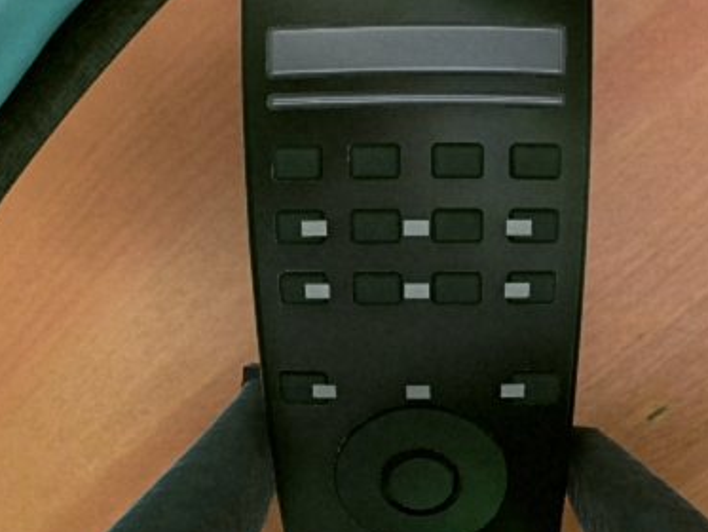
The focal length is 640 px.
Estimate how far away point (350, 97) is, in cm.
7.1
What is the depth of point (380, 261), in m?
0.078
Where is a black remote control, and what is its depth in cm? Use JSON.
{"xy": [420, 388], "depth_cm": 8.0}
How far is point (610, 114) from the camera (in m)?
0.131
